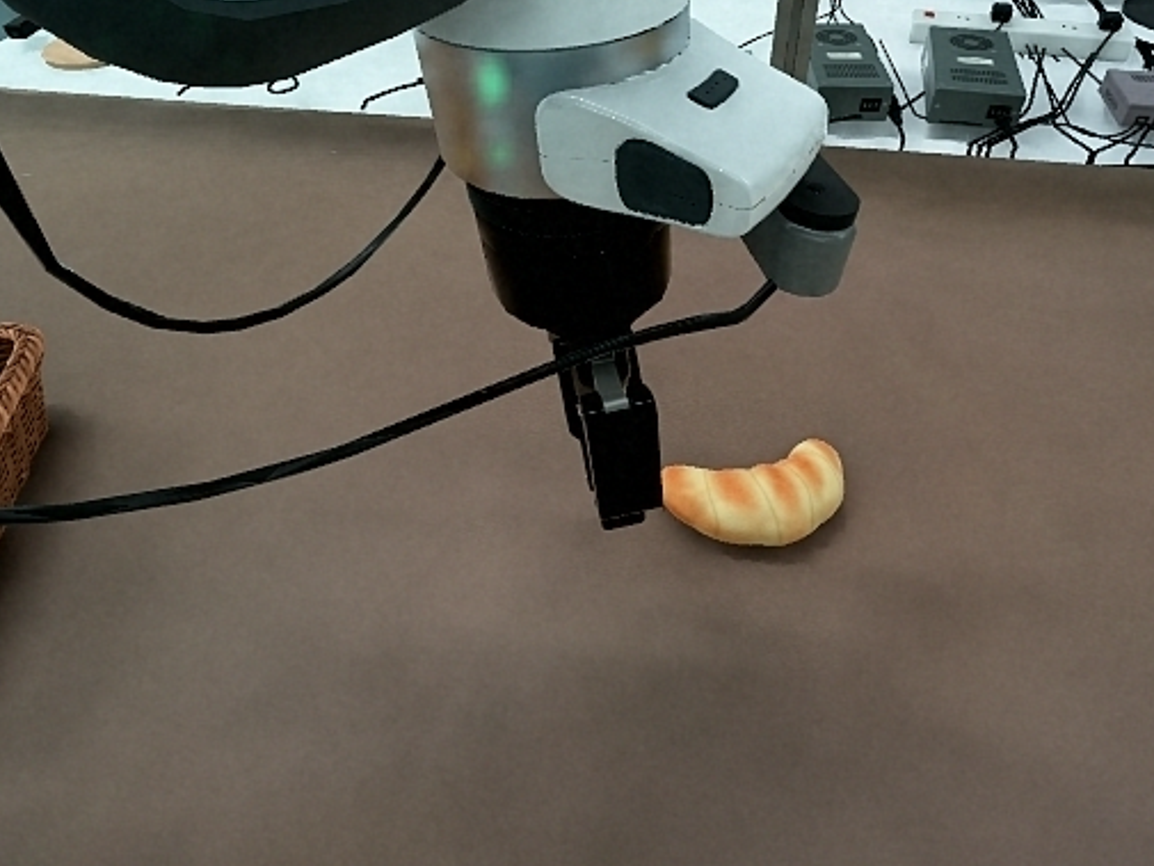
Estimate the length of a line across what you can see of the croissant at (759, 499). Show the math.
Actual span ≈ 11.1 cm
Edge pixels: (674, 516), (843, 483)
Apparent span = √((843 − 674)² + (516 − 483)²) = 172 px
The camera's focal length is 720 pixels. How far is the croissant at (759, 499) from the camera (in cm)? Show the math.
Distance from the camera = focal length × actual span ÷ apparent span = 720 × 11.1 ÷ 172 = 46.5 cm
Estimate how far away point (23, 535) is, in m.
0.48
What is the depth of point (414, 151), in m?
0.84
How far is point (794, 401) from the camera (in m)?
0.56
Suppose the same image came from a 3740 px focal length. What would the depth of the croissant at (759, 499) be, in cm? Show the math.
Distance from the camera = focal length × actual span ÷ apparent span = 3740 × 11.1 ÷ 172 = 241.4 cm
